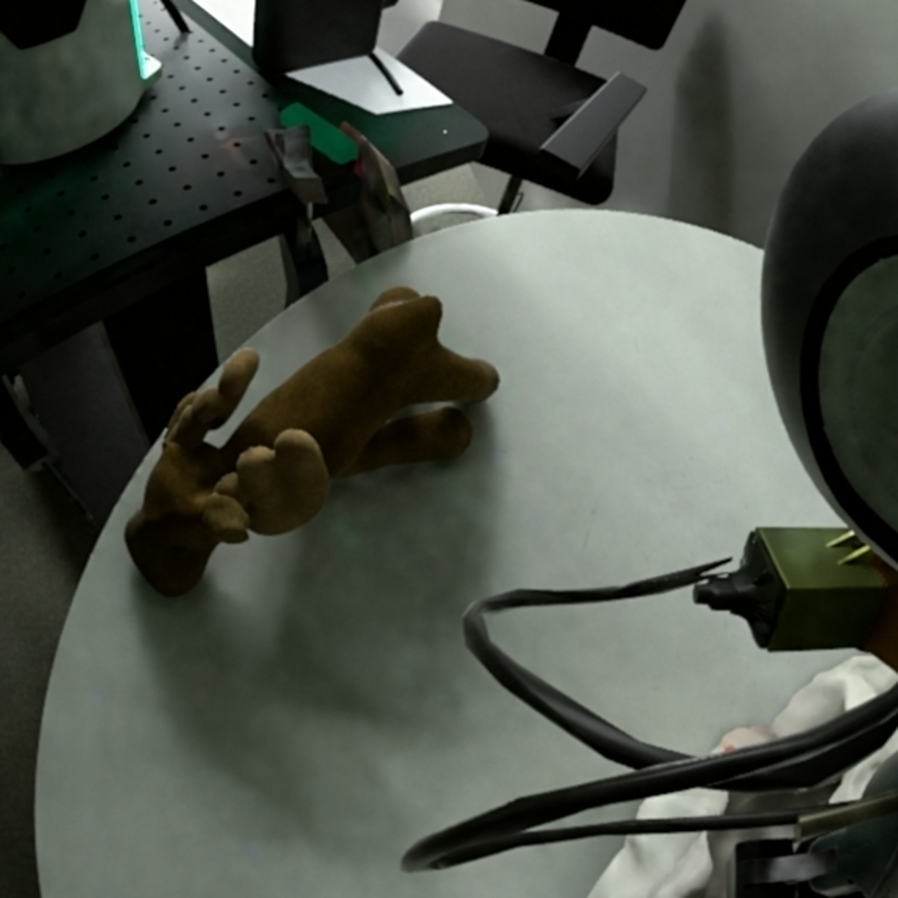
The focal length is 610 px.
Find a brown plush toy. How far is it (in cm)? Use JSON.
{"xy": [259, 494], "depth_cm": 23.3}
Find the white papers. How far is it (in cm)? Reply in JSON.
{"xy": [357, 74], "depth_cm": 47.9}
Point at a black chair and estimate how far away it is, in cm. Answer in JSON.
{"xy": [530, 123], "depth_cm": 92.8}
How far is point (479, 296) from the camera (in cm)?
40.7
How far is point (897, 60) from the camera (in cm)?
63.7
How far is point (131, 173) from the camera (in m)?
0.357
